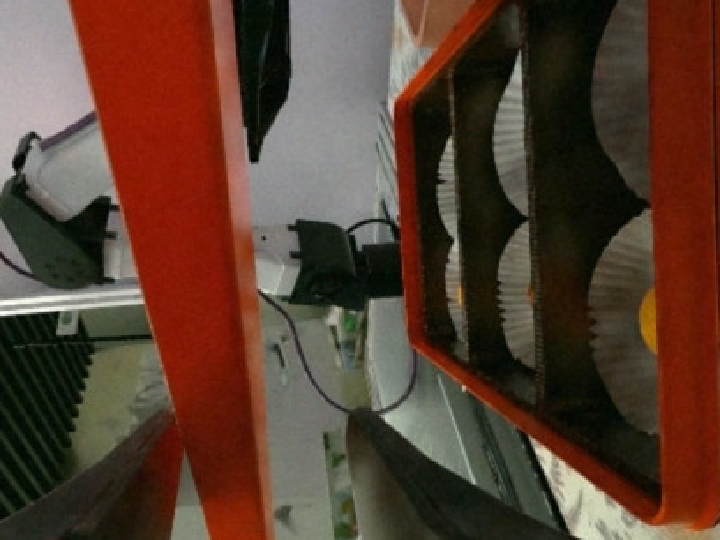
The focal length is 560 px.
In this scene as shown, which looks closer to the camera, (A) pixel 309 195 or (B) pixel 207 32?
(B) pixel 207 32

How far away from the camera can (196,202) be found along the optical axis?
0.074 meters

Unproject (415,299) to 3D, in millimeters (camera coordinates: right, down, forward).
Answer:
(41, 25, 488)

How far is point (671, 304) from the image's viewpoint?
0.562 feet

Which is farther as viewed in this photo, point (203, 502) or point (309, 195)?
point (309, 195)

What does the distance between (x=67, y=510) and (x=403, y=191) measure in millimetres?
425

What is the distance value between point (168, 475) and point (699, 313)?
0.146m

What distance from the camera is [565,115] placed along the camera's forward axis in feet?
0.888

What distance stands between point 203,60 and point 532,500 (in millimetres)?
425

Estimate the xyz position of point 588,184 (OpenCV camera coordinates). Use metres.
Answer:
(0.096, -0.037, 0.273)

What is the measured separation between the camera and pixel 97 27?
0.191 feet

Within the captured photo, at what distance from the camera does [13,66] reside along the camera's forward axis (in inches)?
27.86

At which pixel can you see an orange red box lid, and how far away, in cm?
(191, 193), 7.3 cm

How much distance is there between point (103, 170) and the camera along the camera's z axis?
17.47 inches

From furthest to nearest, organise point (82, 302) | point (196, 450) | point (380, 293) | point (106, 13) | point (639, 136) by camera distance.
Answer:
point (82, 302) > point (380, 293) > point (639, 136) > point (196, 450) > point (106, 13)

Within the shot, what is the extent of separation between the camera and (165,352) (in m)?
0.091

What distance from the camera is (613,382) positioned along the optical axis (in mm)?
274

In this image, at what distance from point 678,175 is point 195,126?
0.475 ft
